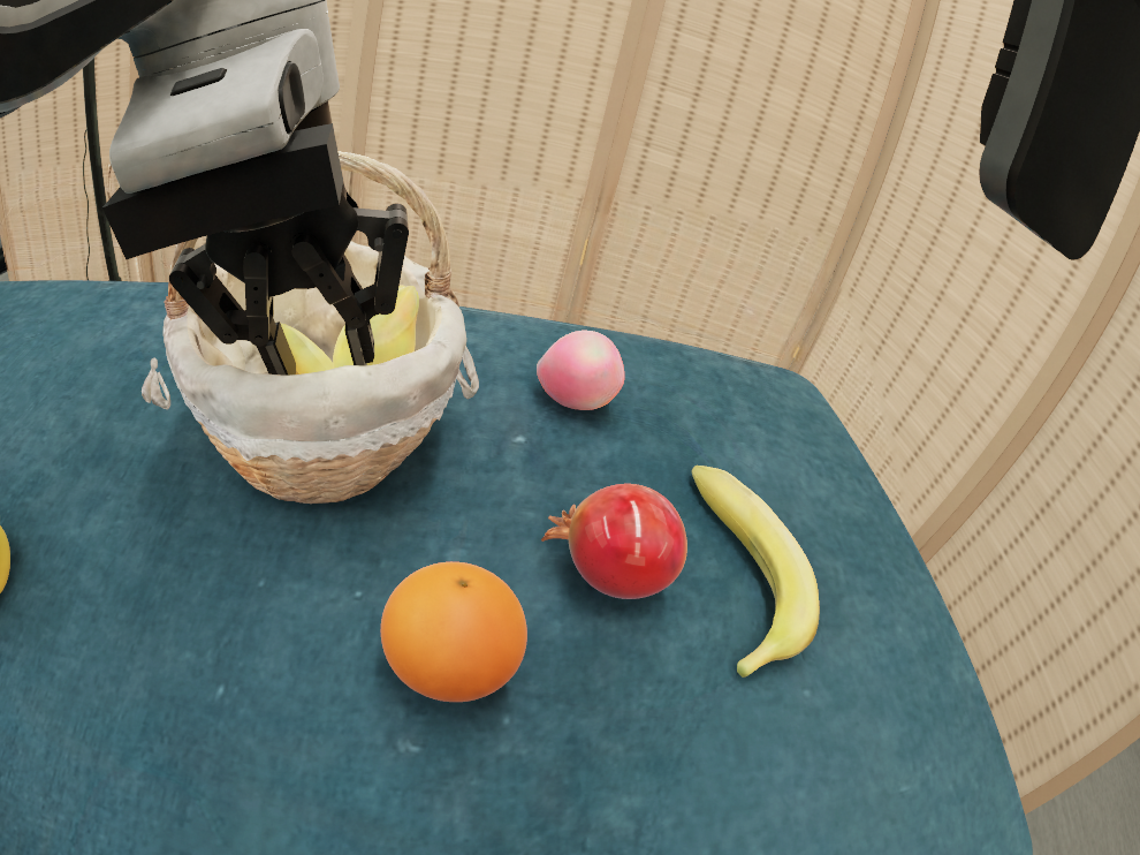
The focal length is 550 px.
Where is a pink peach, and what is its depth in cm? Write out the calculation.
Location: (584, 369)
Edges: (555, 399), (612, 342)
Size in pixels = √((612 - 555)² + (399 - 342)²) = 81 px
Real size ≈ 7.5 cm
Depth = focal length × real size / size in pixels = 550 × 7.5 / 81 = 50.9 cm
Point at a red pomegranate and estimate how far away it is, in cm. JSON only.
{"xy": [637, 554], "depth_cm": 31.5}
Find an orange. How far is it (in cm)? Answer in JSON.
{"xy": [435, 648], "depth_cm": 24.7}
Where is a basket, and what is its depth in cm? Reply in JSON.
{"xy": [311, 453], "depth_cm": 30.0}
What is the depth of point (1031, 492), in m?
0.518
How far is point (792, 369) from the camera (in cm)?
108.9
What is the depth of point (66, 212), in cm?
92.8
